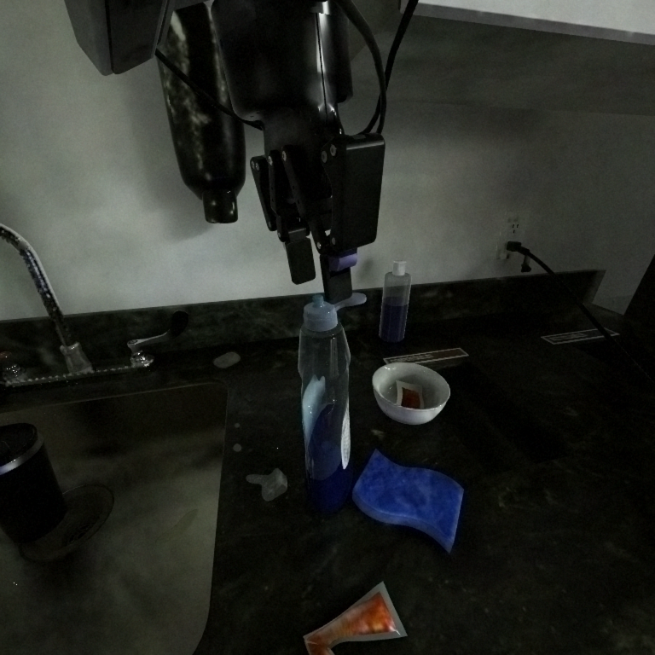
Question: How far into the scene is the blue sponge @ <404, 505>, counting from the camera? Reply in plain English.
Answer: The blue sponge @ <404, 505> is at a depth of 32.1 centimeters.

Question: How far into the scene is the white bowl @ <421, 374>, counting from the camera? Reply in plain English.
Answer: The white bowl @ <421, 374> is at a depth of 49.9 centimeters.

Question: How far into the scene is the clear bottle @ <392, 302>, counting from the camera? Reply in plain English.
Answer: The clear bottle @ <392, 302> is at a depth of 62.5 centimeters.

Question: How far into the scene is the black cup @ <36, 501>, counting from the camera? Reply in plain English.
Answer: The black cup @ <36, 501> is at a depth of 42.4 centimeters.

Question: How far into the scene is the faucet spout @ <27, 254>, counting from the camera? Reply in plain English.
Answer: The faucet spout @ <27, 254> is at a depth of 44.5 centimeters.

Question: How far into the scene is the spot at <415, 347>, counting from the camera? Reply in plain English.
Answer: The spot at <415, 347> is at a depth of 65.3 centimeters.

